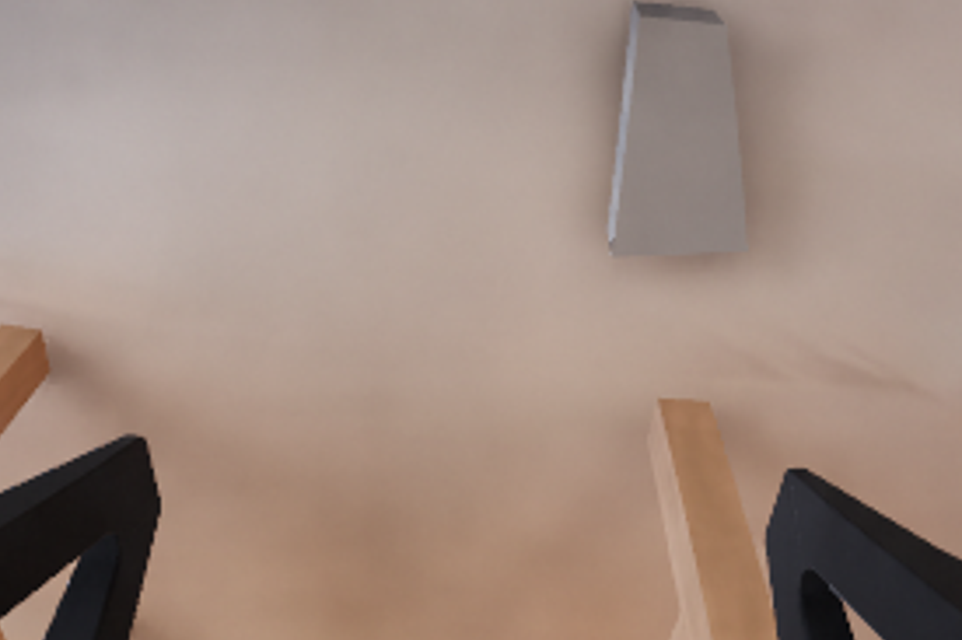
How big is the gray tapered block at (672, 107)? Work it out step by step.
True size ≈ 15.2 cm
Edges: (668, 3), (679, 254)
Size in the image = √((679 - 668)² + (254 - 3)²) = 251 px
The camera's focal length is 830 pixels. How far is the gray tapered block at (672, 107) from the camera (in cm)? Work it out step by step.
Depth = focal length × true size / size in the image = 830 × 15.2 / 251 = 50.3 cm
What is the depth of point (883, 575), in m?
0.076
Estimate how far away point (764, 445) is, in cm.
61.0
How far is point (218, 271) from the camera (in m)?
0.561
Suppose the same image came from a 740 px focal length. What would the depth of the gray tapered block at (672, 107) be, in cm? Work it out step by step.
Depth = focal length × true size / size in the image = 740 × 15.2 / 251 = 44.8 cm
